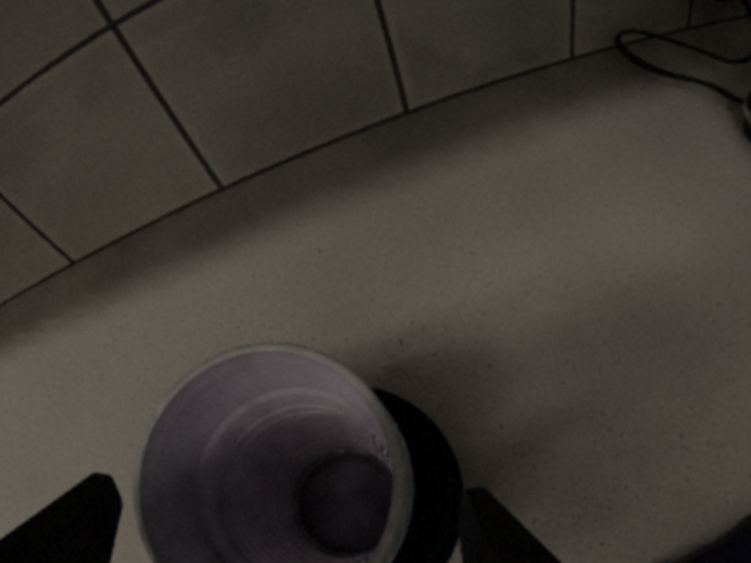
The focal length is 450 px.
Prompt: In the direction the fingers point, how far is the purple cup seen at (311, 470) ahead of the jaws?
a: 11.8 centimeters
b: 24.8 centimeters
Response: a

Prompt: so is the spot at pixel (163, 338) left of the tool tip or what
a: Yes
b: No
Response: a

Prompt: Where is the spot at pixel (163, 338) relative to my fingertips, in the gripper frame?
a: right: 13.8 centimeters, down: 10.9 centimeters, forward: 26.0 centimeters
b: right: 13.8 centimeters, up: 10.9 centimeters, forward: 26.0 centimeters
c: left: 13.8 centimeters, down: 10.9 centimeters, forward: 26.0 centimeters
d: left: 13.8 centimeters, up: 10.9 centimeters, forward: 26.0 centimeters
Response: c

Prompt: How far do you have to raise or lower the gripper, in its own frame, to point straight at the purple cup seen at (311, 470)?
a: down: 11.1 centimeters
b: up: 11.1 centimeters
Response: a

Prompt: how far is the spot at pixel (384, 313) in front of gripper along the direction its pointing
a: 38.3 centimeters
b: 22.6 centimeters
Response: b

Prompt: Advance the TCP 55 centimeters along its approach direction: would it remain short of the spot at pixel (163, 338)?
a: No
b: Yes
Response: a

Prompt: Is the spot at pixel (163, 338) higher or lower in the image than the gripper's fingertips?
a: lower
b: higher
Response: b

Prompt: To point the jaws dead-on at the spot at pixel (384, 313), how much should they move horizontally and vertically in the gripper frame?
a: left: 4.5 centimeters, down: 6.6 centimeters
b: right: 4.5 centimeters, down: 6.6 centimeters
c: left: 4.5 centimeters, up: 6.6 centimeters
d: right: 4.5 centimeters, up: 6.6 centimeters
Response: b

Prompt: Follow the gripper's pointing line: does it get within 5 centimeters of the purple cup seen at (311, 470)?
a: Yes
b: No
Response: b

